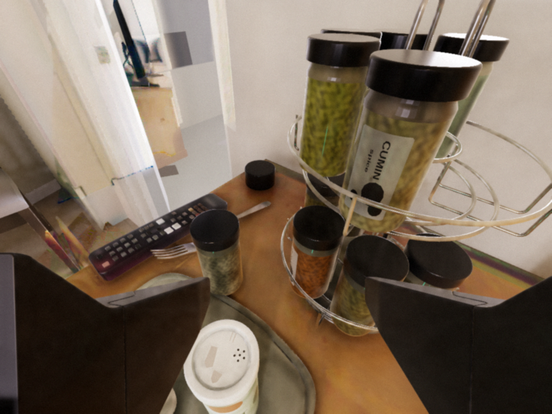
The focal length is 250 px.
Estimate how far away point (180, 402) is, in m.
0.198
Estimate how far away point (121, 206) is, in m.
1.540
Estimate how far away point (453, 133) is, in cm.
20.8
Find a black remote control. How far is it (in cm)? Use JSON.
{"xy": [118, 251], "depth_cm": 28.6}
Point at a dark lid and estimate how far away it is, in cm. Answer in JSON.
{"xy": [263, 171], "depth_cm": 41.3}
